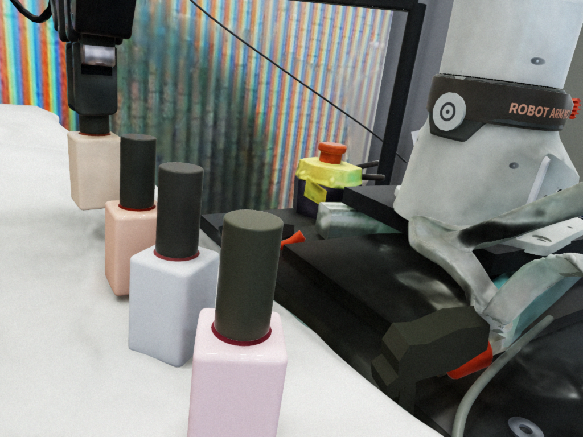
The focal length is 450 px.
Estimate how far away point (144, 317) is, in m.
0.180
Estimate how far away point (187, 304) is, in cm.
17.4
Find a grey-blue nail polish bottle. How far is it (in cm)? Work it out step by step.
Location: (159, 330)
Endpoints: (170, 365), (174, 258)
Size in the image = √((174 − 170)² + (365 − 258)²) = 107 px
Physical size ≈ 4.4 cm
Distance from the camera = focal length × physical size ÷ size in the image = 450 × 4.4 ÷ 107 = 18.5 cm
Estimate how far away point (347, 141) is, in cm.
159.8
